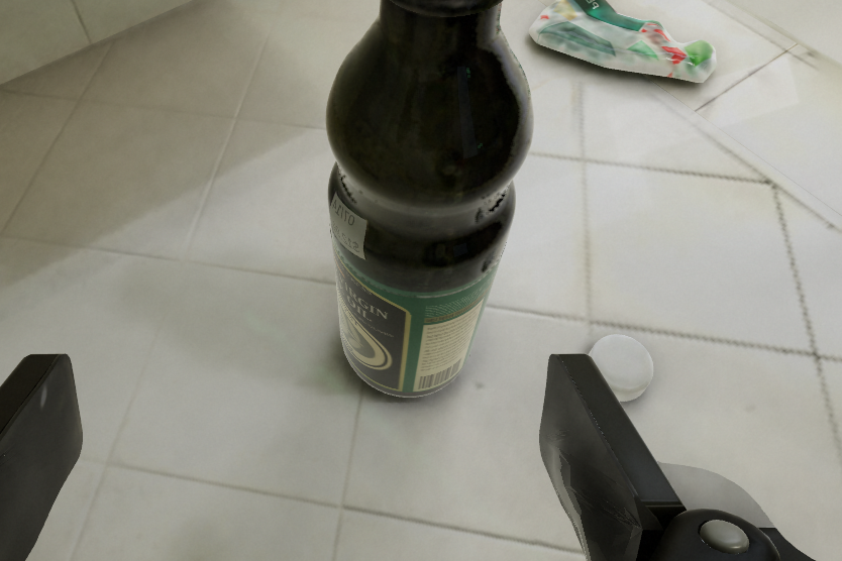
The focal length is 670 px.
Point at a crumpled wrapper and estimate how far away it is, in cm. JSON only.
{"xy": [576, 17], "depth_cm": 46.1}
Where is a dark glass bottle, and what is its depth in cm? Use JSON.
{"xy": [442, 54], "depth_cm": 16.7}
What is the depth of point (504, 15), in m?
0.491
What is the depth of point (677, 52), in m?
0.434
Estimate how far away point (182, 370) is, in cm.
33.4
